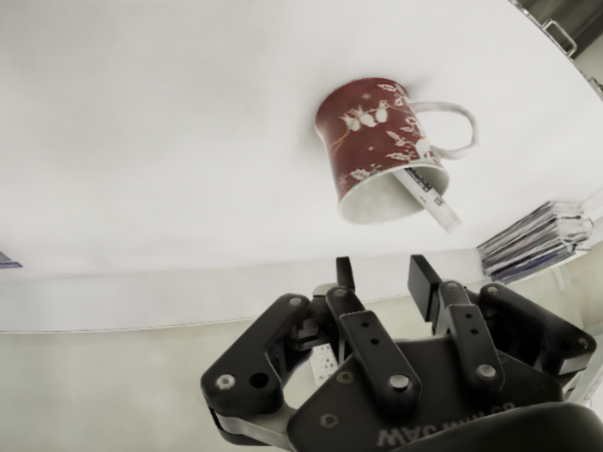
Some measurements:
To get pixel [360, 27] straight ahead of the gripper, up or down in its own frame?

Up

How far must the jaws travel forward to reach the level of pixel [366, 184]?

About 12.7 cm

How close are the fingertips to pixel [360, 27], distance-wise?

About 16.5 cm

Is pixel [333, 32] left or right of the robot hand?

Left

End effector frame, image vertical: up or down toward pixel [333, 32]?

Up

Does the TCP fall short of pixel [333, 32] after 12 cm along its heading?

No

